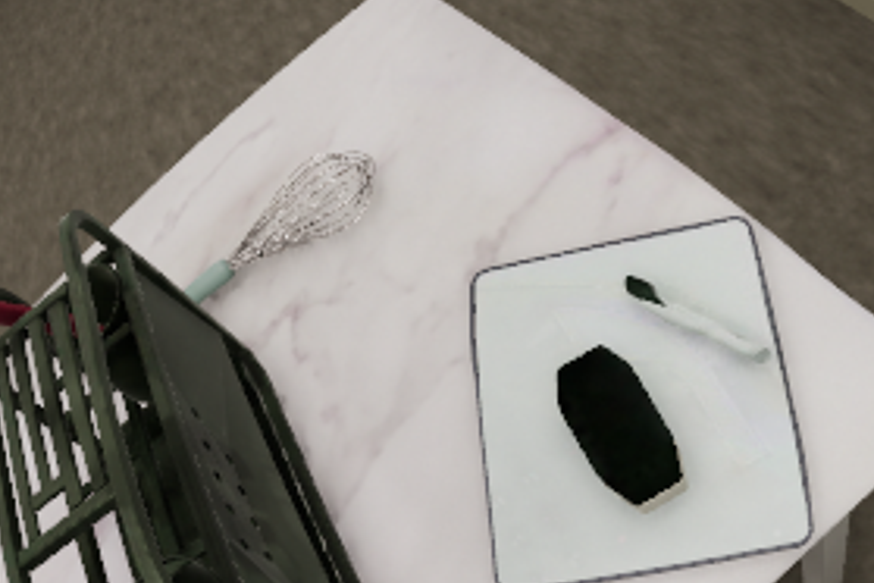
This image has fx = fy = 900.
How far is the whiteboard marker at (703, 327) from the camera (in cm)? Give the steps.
True span ≈ 11.9 cm
Opposite edges: (623, 283), (767, 363)
Apparent span = √((767 - 623)² + (363 - 283)²) = 165 px
Depth = focal length · true span / apparent span = 900 · 11.9 / 165 = 64.9 cm
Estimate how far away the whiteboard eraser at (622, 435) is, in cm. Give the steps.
True span ≈ 11.9 cm
Opposite edges: (577, 357), (663, 504)
Apparent span = √((663 - 577)² + (504 - 357)²) = 170 px
Depth = focal length · true span / apparent span = 900 · 11.9 / 170 = 63.0 cm
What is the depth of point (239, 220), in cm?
82.8
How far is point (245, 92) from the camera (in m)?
2.028
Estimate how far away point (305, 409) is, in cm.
71.1
